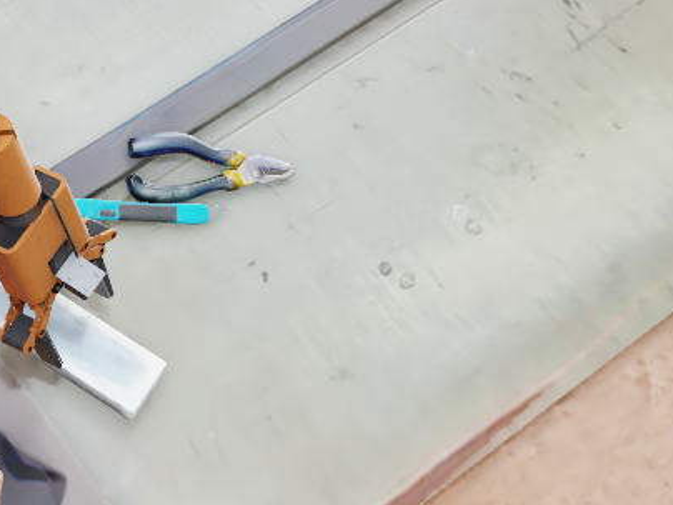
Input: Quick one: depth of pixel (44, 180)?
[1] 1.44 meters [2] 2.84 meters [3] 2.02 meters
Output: [1]
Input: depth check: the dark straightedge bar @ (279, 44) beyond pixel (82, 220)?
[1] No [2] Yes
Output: [2]
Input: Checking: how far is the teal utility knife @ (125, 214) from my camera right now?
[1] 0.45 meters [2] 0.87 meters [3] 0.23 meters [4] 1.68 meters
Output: [4]
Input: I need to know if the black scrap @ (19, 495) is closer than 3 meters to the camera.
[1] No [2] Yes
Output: [2]
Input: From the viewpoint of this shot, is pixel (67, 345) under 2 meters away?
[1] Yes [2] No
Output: [1]
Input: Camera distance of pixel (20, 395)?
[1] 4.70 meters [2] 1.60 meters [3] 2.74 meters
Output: [2]
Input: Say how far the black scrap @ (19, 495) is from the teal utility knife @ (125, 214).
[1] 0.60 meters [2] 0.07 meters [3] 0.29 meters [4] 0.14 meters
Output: [3]
